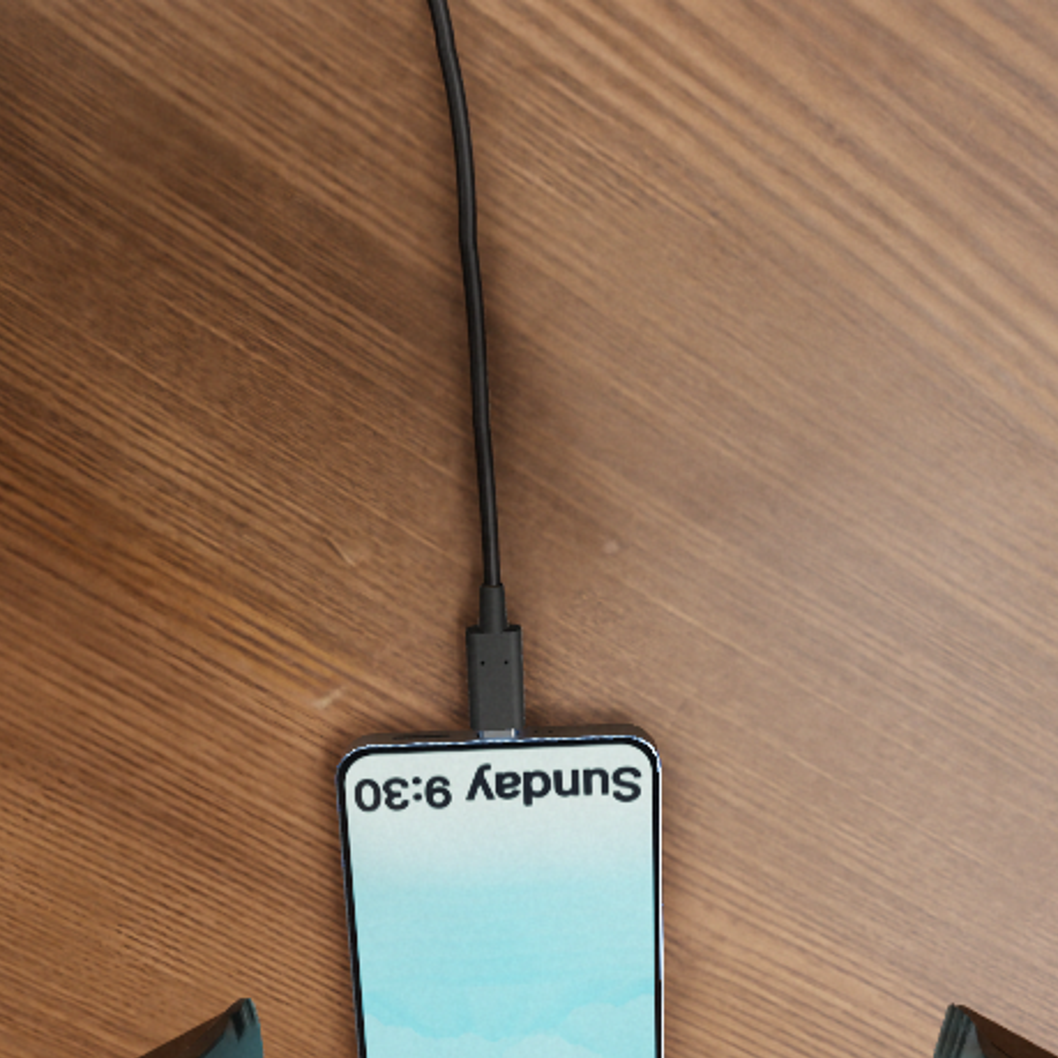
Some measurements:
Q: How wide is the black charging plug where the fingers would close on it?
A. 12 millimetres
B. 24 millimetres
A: A.
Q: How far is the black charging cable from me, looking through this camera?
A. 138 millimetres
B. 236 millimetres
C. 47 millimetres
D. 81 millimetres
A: B.
